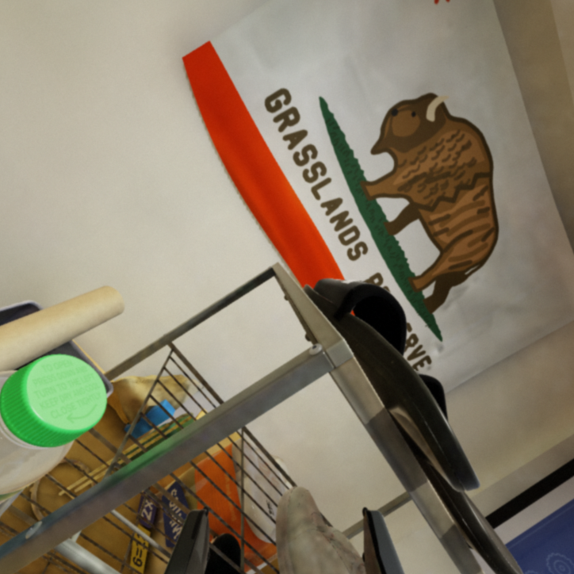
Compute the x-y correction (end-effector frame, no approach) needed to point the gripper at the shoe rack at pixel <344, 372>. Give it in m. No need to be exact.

right by 0.03; up by 0.04

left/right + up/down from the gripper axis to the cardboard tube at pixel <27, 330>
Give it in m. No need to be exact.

left by 0.27; up by 0.04

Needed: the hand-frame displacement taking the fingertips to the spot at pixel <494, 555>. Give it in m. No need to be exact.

right by 0.15; down by 0.10; forward by 0.09

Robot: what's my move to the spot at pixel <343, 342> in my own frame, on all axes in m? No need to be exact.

right by 0.03; up by 0.06; forward by 0.05

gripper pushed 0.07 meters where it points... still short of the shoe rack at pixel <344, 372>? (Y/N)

N.

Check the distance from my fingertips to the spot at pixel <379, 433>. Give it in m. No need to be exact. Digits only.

0.09

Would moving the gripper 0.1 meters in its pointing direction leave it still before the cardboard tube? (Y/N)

Y.

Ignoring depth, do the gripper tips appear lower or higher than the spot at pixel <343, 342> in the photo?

Lower.

